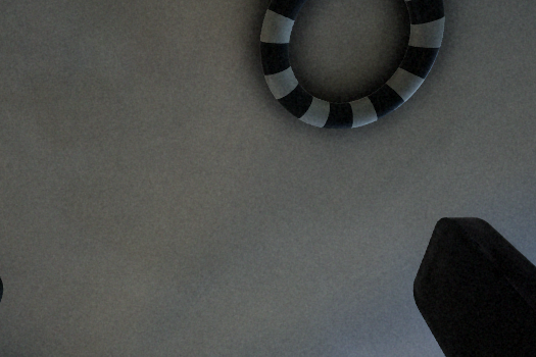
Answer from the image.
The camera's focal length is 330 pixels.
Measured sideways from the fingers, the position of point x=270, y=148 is two centimetres right.
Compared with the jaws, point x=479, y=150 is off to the right.
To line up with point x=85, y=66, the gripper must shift left.
